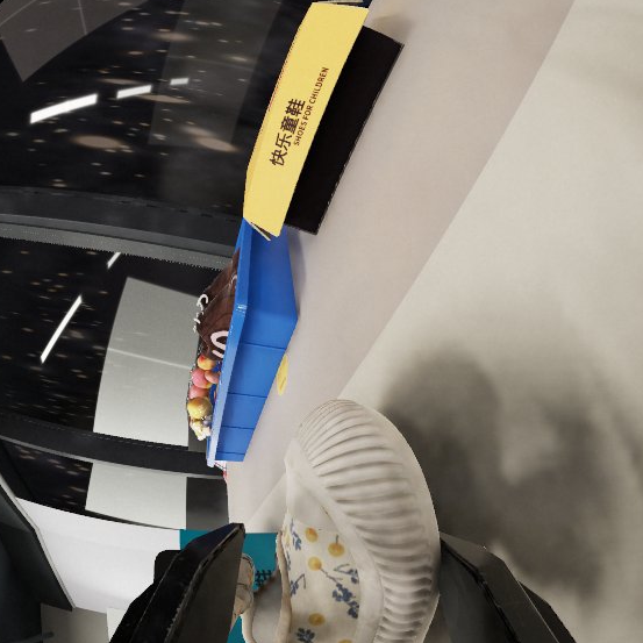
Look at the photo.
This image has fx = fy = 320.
<question>How close are the fingertips to the blue plastic tray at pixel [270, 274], distance-wise?
A) 295 mm B) 71 mm C) 35 mm D) 145 mm</question>
<answer>A</answer>
<question>Lateral offset, tool tip to the yellow box at pixel [326, 98]?</question>
<answer>10 mm to the left</answer>
<question>How far does the arm still need to advance before the fingertips are even with the yellow box at pixel [326, 98]?
A) 144 mm B) 83 mm</question>
<answer>A</answer>
<question>Up or down relative to the camera picture to get the arm pointing at the yellow box at pixel [326, 98]?
A) up B) down</question>
<answer>A</answer>
